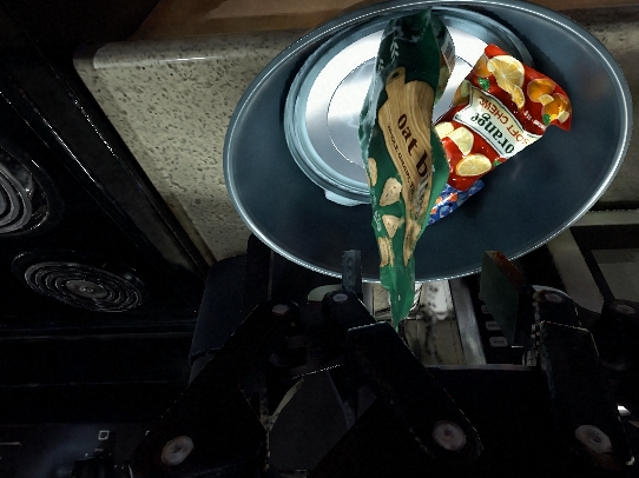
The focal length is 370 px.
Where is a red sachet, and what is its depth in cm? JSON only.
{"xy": [487, 105], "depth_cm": 31.3}
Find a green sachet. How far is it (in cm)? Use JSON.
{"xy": [403, 72], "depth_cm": 22.1}
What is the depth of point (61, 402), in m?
0.60
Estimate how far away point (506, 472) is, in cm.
6.6
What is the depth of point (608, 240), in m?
0.44
